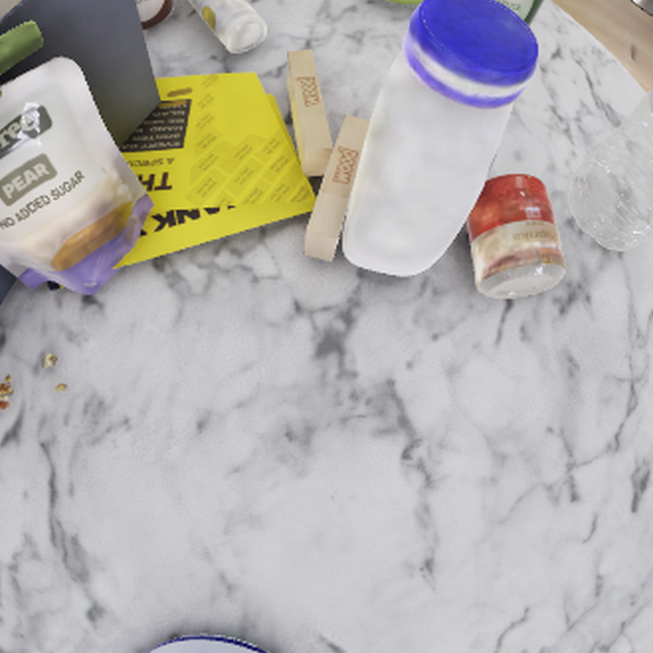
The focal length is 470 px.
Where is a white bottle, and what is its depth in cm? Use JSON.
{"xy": [434, 171], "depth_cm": 14.6}
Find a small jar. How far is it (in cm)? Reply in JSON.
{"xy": [507, 242], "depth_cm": 21.0}
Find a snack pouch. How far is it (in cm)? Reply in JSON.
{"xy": [28, 202], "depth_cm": 14.6}
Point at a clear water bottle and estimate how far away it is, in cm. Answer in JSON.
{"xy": [652, 179], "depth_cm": 20.7}
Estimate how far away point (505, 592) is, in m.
0.187
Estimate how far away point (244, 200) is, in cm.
23.1
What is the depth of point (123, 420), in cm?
18.7
